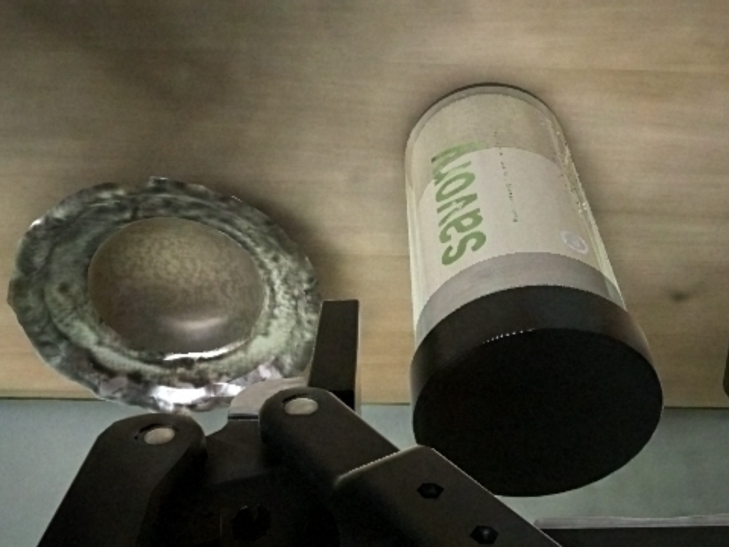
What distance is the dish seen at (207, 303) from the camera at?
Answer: 28.4 cm
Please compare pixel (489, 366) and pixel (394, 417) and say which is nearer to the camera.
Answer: pixel (489, 366)
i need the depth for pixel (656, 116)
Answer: 24.1 cm
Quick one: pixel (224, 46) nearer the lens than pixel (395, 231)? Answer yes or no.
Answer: yes
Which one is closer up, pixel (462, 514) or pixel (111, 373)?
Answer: pixel (462, 514)
